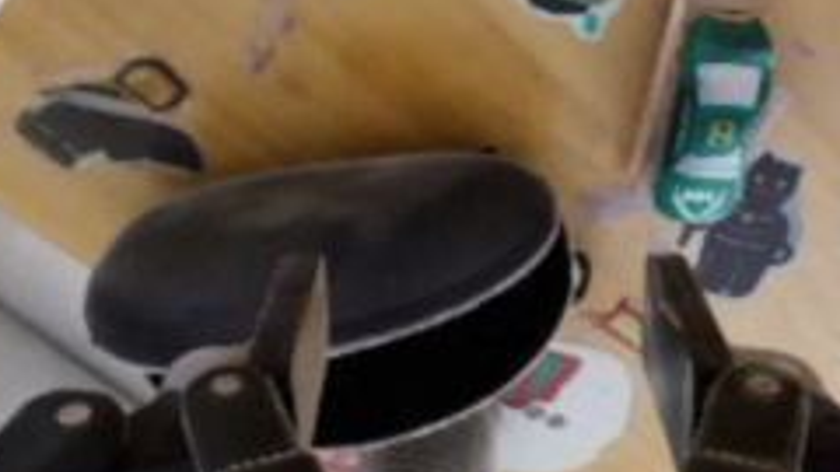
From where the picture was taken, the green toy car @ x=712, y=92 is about 0.285 m away.
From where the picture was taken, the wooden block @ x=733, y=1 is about 0.292 m away.
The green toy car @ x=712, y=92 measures 0.026 m across.
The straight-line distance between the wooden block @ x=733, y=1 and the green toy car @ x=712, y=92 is 0.028 m.
